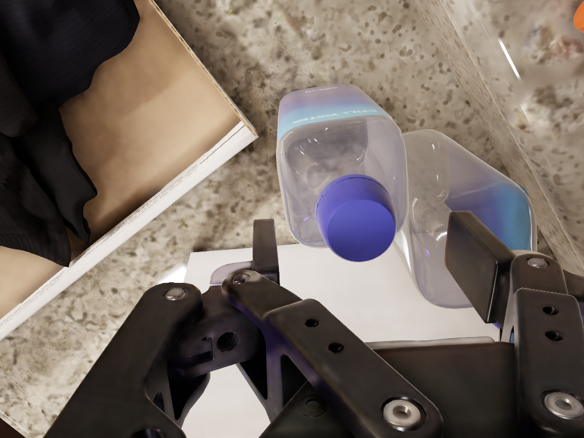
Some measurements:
Question: which way to nudge the arm for the surface at (521, 155), left or right
Answer: right

Question: which way to nudge the arm for the surface at (227, 255), left or right
Answer: left

Question: which way to nudge the arm for the surface at (137, 116), left or right
Answer: left

Question: find the forward offset of the surface at (227, 255) from the fingertips along the gripper's axis
Answer: 17.2 cm

Question: In the image seen by the wrist camera, must the arm shift upward or downward to aim at the surface at (227, 255)?
Answer: down

